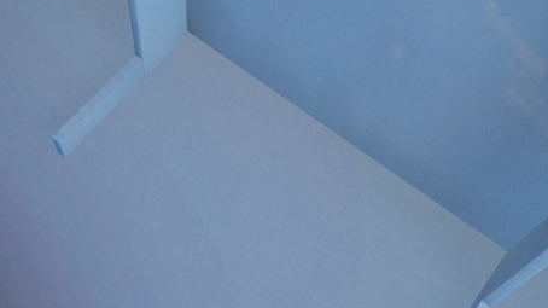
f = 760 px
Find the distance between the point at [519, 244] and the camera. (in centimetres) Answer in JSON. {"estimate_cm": 122.0}
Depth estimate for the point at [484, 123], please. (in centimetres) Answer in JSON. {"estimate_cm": 108.7}
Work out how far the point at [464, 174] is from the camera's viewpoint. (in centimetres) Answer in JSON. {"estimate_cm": 121.4}
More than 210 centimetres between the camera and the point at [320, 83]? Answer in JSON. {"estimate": false}
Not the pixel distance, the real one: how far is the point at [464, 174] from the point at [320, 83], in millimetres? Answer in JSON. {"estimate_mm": 276}
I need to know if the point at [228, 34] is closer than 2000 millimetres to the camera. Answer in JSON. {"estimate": true}
